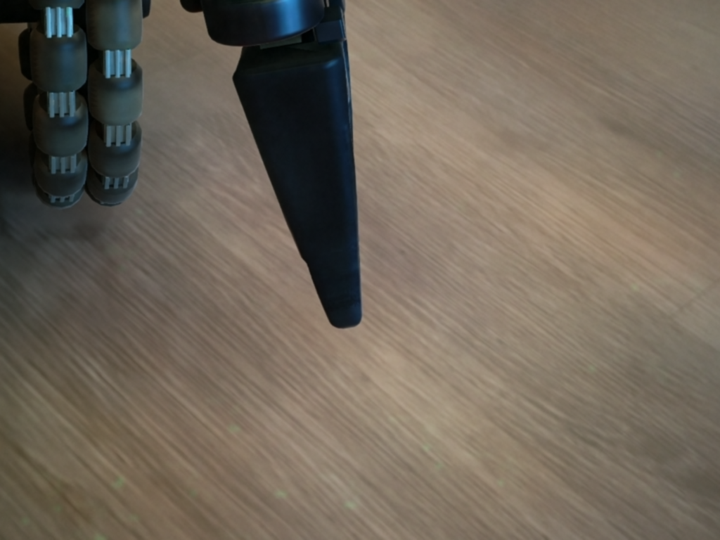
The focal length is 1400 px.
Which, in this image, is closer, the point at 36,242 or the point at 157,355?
the point at 157,355

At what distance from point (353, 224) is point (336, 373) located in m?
0.289

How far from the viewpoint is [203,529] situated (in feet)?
1.803

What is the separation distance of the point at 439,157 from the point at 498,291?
10.1 centimetres

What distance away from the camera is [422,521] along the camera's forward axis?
0.564m

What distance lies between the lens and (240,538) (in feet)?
1.799

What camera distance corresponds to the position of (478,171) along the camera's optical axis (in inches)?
28.79

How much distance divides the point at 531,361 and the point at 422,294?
0.202ft

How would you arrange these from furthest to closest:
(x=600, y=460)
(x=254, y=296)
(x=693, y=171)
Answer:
(x=693, y=171) > (x=254, y=296) > (x=600, y=460)

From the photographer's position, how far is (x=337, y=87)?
308mm

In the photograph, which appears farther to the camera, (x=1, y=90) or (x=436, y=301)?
(x=1, y=90)

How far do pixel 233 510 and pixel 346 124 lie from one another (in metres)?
0.278

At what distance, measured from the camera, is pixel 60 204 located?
2.040ft

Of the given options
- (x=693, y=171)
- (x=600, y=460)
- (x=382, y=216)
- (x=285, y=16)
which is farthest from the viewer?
(x=693, y=171)

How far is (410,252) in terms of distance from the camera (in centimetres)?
68.0

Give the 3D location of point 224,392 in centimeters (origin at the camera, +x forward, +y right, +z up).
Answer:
(60.2, -5.8, -5.3)

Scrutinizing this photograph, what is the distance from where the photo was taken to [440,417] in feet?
1.986

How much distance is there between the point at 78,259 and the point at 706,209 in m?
0.322

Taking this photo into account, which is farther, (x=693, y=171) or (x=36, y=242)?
(x=693, y=171)

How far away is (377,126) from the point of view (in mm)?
750

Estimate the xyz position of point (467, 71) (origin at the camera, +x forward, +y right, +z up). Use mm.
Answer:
(796, 61, 113)

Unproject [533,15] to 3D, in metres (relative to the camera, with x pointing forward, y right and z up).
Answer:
(0.846, 0.105, 0.154)

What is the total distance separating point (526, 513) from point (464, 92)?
288mm
